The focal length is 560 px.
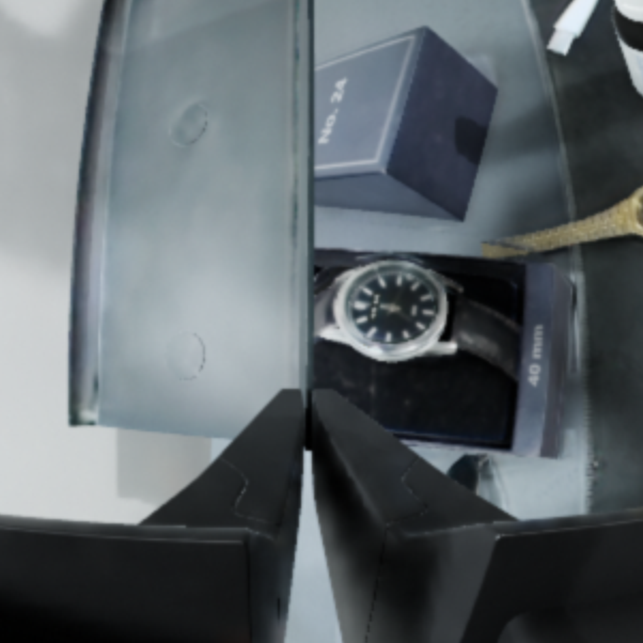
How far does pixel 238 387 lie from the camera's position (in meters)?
0.121

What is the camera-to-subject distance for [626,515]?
0.037 meters

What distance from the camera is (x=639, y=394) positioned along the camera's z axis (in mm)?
206

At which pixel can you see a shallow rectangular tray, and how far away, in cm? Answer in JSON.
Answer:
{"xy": [161, 165], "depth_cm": 13.4}

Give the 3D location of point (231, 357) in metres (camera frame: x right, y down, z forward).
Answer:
(-0.020, 0.008, 0.122)

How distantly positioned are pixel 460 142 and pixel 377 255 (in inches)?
3.48

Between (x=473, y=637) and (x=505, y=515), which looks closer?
(x=473, y=637)

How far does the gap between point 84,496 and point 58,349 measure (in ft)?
0.277

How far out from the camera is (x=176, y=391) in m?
0.127

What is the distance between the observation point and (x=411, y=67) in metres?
0.248

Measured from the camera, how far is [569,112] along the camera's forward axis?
0.829 feet

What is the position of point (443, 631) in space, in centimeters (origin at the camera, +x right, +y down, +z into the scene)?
(1.1, 2.7, 4.3)

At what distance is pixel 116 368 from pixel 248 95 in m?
0.075

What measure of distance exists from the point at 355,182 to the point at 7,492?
0.778 ft

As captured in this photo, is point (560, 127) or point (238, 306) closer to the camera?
point (238, 306)

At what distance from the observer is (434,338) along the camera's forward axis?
203mm

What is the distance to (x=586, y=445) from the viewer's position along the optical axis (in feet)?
0.707

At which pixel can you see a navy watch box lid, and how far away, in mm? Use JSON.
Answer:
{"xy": [394, 116], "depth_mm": 248}

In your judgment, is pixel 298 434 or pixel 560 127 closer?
pixel 298 434
